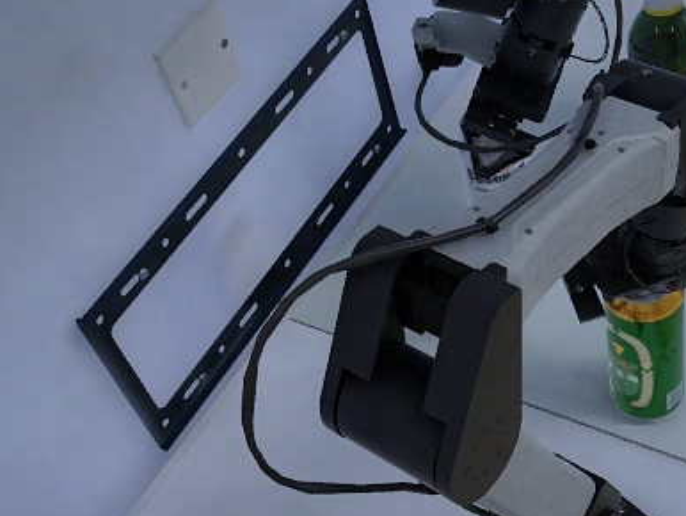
Does the spot at pixel <400, 338> appear deeper in the image than the black wall bracket at <377, 145>? Yes or no?
Answer:
No
Can you tell how far the square panel at <208, 68> is from the camera?
Answer:
103.9 cm
Depth-wise, which is further back, the spot at pixel <503, 443> or the spot at pixel <622, 367>?
Answer:
The spot at pixel <622, 367>
Give the depth of the spot at pixel <335, 358> relative to the camera.
Answer:
60.9 cm
If I'm looking through this camera, how far away is the spot at pixel <473, 217>?
Answer:
60.4 cm
is the spot at pixel <281, 96> behind the spot at pixel <624, 61> depth-wise
Yes or no?
Answer:
Yes
